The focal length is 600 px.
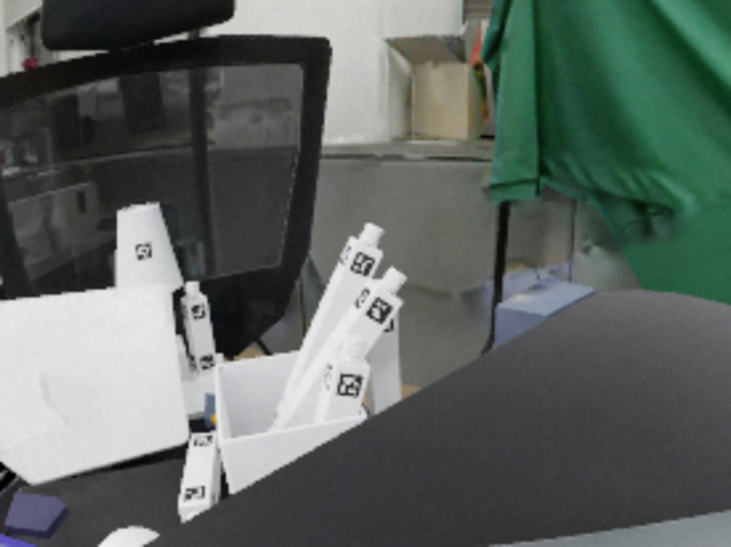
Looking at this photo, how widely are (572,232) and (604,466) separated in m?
1.343

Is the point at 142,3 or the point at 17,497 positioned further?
the point at 142,3

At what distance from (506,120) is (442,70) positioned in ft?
0.936

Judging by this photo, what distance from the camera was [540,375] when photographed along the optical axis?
0.759 feet

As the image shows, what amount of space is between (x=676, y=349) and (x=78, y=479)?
60.4 centimetres

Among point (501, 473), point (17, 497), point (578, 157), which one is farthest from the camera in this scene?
point (578, 157)

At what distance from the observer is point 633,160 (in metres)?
1.191

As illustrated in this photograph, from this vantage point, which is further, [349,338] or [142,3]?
[142,3]

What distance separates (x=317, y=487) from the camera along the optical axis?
16.9cm

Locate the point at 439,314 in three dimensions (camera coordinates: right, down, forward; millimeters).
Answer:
(217, 120, 1736)

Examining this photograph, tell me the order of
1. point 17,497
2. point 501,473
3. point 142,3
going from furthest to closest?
point 142,3 > point 17,497 > point 501,473

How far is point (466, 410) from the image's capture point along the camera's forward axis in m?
0.208

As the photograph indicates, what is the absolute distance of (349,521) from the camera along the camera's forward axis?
0.500 ft

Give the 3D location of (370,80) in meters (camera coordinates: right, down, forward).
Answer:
(0.001, -0.603, 1.823)

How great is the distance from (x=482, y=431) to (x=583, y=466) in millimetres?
38

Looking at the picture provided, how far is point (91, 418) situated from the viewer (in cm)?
59.8

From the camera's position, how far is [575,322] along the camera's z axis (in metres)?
0.288

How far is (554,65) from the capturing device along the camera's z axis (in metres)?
1.293

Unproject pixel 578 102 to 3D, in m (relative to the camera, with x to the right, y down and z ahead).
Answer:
(0.463, -0.403, 1.270)

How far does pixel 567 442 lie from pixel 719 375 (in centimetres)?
9.3

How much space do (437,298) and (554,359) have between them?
1488 millimetres

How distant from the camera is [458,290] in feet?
5.515

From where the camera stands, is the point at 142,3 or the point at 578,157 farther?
the point at 578,157
